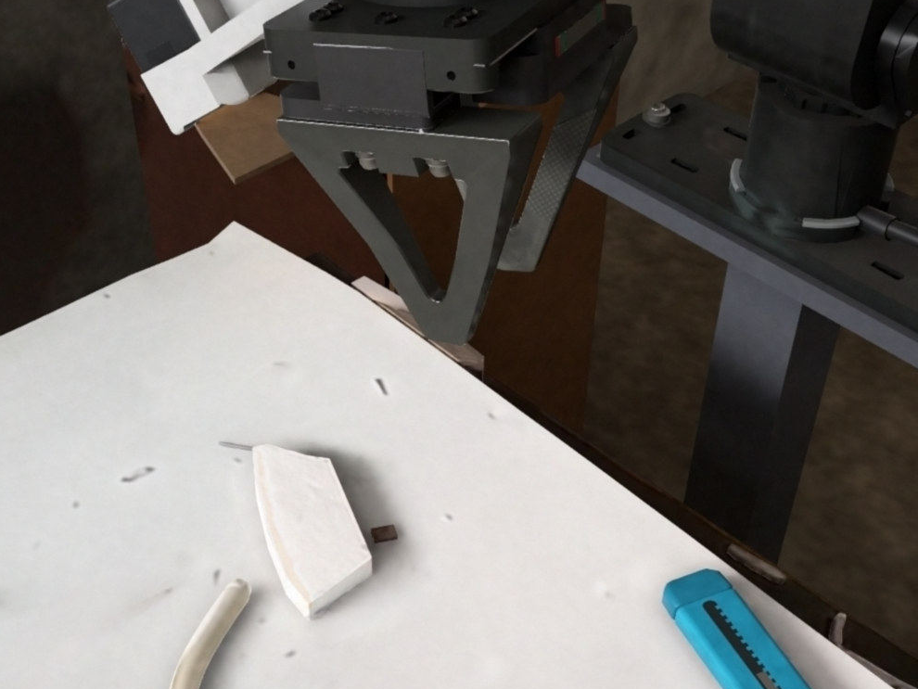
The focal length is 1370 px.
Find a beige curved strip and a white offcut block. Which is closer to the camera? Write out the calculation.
Beige curved strip: at (203, 653), depth ≈ 45.5 cm
White offcut block: at (300, 484), depth ≈ 50.9 cm
Compare the depths: 45.5 < 50.9
Closer: beige curved strip
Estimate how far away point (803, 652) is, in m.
0.454
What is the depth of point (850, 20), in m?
0.512
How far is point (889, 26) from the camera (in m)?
0.518
